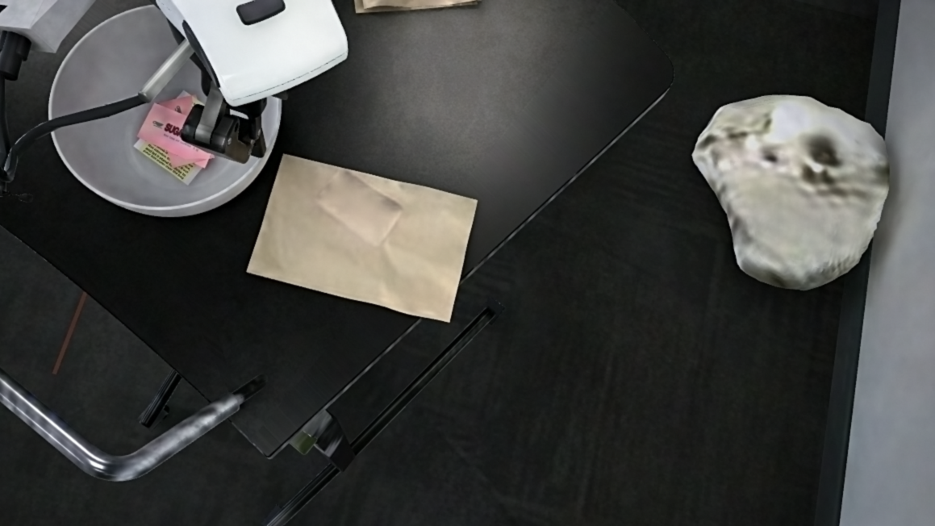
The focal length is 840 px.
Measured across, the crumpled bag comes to 34 cm.
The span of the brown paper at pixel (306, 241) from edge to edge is 10 cm.
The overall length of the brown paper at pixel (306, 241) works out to 16 cm.
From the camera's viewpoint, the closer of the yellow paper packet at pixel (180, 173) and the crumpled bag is the yellow paper packet.
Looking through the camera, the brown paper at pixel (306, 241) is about 67 cm away.
